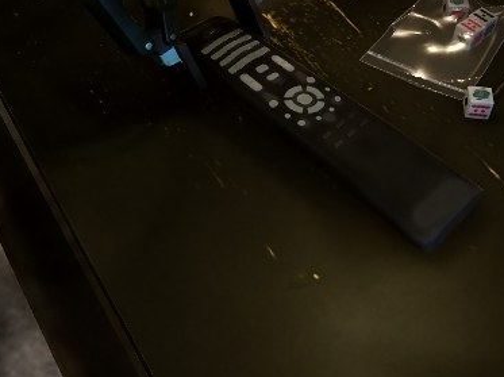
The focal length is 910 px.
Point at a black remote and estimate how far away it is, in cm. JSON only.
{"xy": [426, 204], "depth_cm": 54.7}
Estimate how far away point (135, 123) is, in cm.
62.5
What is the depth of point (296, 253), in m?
0.555
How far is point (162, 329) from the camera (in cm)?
52.0
